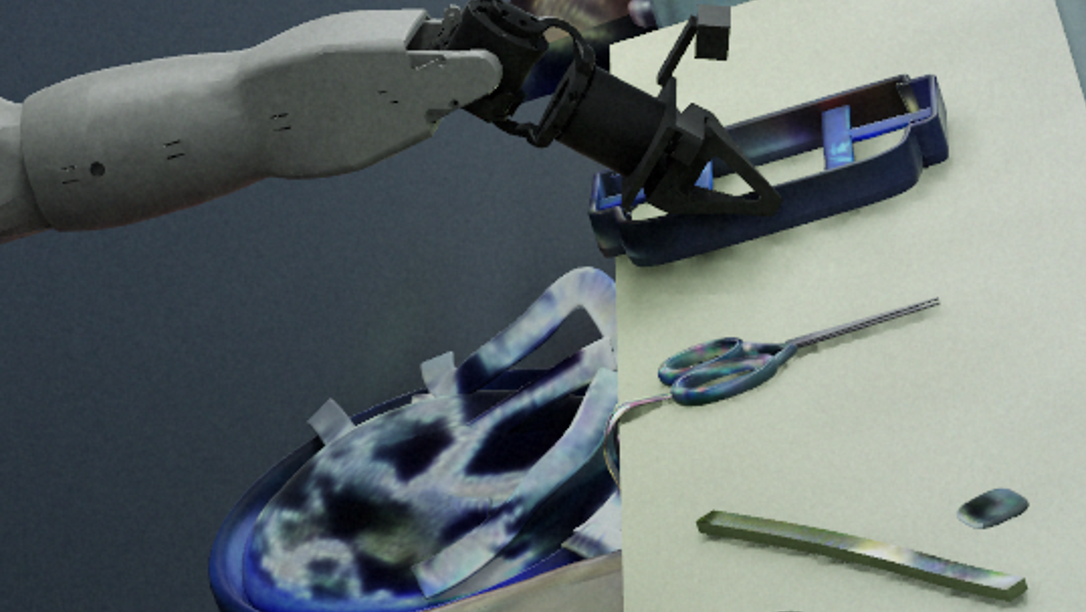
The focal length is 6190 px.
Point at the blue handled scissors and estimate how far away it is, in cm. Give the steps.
Location: (677, 376)
Opposite edges: (668, 386), (937, 297)
Apparent span = √((937 - 668)² + (386 - 297)²) = 283 px
Physical span ≈ 18.2 cm
Distance from the camera = focal length × physical span / apparent span = 6190 × 18.2 / 283 = 398.1 cm
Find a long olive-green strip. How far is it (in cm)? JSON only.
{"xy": [788, 538], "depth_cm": 367.9}
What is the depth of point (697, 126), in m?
4.133
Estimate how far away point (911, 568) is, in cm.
358.6
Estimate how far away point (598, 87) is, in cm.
412.3
